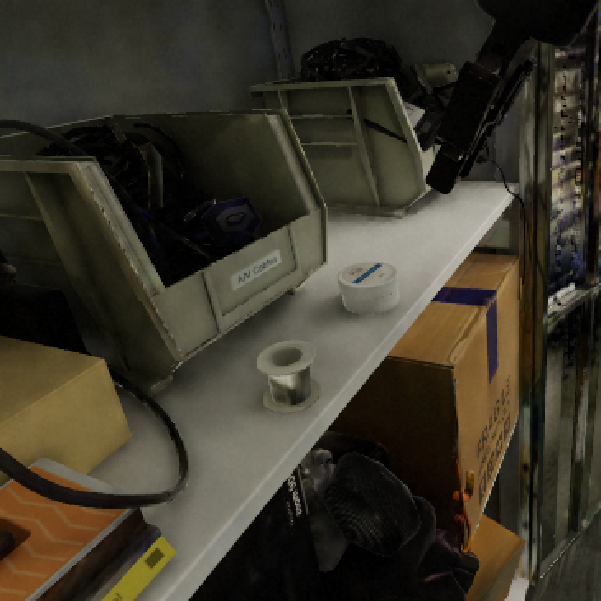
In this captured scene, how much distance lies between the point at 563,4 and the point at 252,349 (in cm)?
33.9

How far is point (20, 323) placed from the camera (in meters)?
0.418

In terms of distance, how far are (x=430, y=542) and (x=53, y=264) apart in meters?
0.504

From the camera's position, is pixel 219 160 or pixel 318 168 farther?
pixel 318 168

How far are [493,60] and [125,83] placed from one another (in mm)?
491

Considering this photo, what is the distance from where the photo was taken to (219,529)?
0.307 m

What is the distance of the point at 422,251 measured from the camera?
24.35 inches

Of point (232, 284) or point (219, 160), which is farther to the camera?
point (219, 160)

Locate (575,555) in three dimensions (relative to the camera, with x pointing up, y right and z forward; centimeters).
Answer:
(-66.6, 72.6, 136.5)

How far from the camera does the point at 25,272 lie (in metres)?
0.492

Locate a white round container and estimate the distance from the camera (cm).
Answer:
(374, 293), 48.6 cm

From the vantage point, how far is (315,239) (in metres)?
0.518

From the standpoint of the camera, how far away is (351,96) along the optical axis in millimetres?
703

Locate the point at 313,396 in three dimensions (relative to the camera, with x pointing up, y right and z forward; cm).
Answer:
(-6.7, 1.3, 39.7)

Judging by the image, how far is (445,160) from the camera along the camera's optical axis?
1.319ft

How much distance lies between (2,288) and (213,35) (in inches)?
20.60

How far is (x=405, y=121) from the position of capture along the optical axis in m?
0.667
